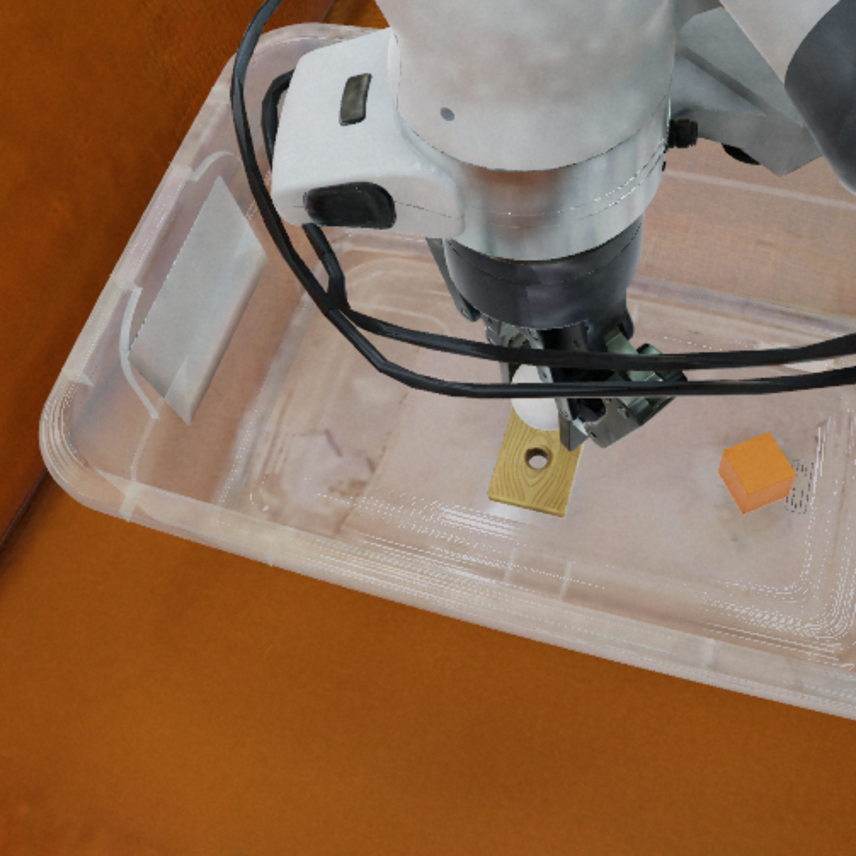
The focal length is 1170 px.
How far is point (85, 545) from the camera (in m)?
0.618
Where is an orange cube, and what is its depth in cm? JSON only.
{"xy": [753, 472], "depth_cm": 55.3}
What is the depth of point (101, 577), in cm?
60.4
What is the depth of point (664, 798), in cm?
51.2
